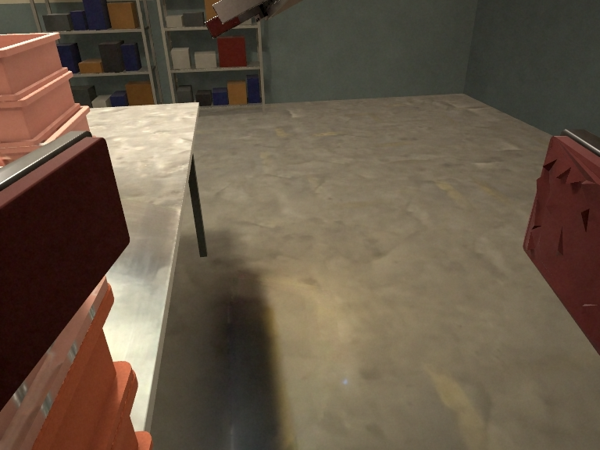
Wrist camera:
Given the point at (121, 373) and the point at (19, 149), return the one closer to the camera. Of the point at (19, 149) and the point at (121, 373), the one nearer the lens is the point at (121, 373).
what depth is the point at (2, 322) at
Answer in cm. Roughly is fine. The estimated depth of the point at (2, 322) from the camera is 5 cm.
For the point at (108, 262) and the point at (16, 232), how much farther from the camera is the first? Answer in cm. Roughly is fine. The distance from the camera to the point at (108, 262) minus the distance to the point at (16, 232) comes out to 2 cm.
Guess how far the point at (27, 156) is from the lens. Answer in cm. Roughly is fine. In this image, the depth of the point at (27, 156) is roughly 6 cm.
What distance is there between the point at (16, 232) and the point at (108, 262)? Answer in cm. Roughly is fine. A straight line from the point at (16, 232) to the point at (108, 262) would be 2 cm long.
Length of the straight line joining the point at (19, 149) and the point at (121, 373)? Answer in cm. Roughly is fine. Measured in 3D, the distance from the point at (19, 149) to the point at (121, 373) is 99 cm.
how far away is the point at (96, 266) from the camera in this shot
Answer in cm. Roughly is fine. The scene depth at the point at (96, 266) is 7 cm.
